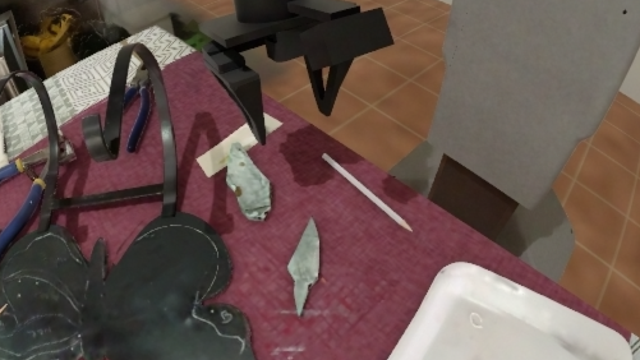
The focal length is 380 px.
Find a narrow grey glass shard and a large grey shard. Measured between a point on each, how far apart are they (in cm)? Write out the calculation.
Narrow grey glass shard: pixel (307, 259), depth ≈ 31.3 cm
Large grey shard: pixel (258, 199), depth ≈ 36.2 cm
Gap across the image ≈ 6.5 cm
Depth gap = 36.2 − 31.3 = 4.9 cm
Straight-line distance = √(gap across the image² + depth gap²) = √(6.5² + 4.9²) = 8.1 cm
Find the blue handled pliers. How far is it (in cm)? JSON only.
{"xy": [12, 227], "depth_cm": 31.2}
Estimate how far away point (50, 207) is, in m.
0.338
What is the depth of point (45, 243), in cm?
31.5
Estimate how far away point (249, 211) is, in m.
0.352
